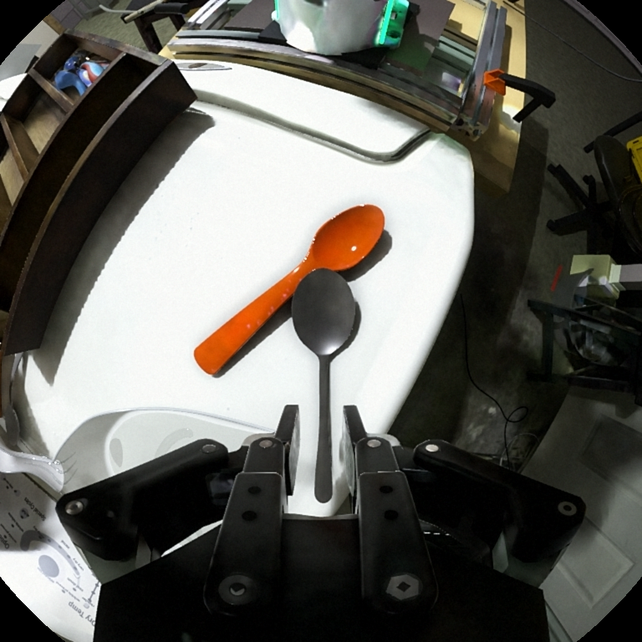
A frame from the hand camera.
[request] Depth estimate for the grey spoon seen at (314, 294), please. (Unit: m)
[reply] It's 0.175 metres away.
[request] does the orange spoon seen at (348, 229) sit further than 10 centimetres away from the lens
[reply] Yes
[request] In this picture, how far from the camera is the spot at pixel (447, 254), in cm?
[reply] Roughly 17.9 centimetres from the viewpoint.
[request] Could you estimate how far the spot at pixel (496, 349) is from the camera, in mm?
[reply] Roughly 1134 millimetres from the viewpoint.
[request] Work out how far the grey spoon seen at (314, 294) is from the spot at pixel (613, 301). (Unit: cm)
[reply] Estimated: 177.5 centimetres.
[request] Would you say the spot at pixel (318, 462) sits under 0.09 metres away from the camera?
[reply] No
